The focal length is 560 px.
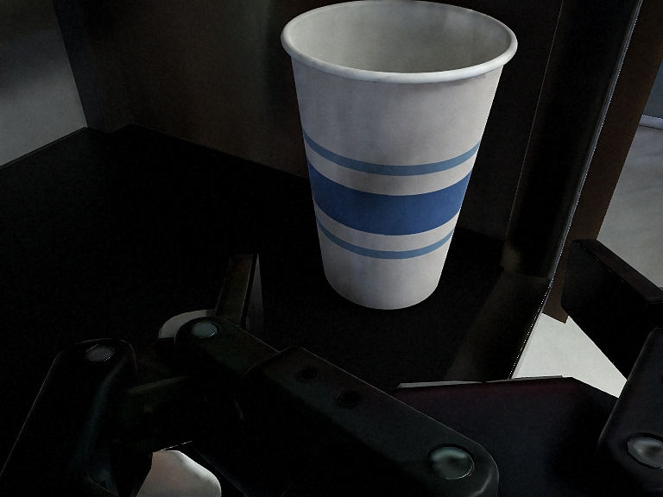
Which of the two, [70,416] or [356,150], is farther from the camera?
[356,150]

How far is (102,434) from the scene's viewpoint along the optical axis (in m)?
0.088

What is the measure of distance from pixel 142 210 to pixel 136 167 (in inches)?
2.01

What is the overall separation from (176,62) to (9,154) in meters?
0.126

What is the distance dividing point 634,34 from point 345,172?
0.132 m

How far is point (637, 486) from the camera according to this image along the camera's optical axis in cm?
6.9

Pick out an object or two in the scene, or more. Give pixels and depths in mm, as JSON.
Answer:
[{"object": "paper cup", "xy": [367, 142], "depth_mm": 199}]

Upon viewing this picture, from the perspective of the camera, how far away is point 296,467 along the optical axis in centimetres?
9.8

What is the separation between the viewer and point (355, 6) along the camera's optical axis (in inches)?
9.61

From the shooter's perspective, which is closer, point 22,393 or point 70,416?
point 70,416

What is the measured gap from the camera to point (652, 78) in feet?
0.764

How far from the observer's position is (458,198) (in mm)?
230

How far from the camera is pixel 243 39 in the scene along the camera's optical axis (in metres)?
0.326

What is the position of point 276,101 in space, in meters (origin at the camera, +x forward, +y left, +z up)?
(0.338, 0.033, 0.088)

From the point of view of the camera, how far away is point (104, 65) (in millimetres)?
379

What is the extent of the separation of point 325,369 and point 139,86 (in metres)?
0.359

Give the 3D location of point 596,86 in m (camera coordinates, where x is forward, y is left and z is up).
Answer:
(0.217, -0.102, 0.062)

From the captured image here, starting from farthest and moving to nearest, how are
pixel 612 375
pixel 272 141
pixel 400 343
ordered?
pixel 612 375 → pixel 272 141 → pixel 400 343
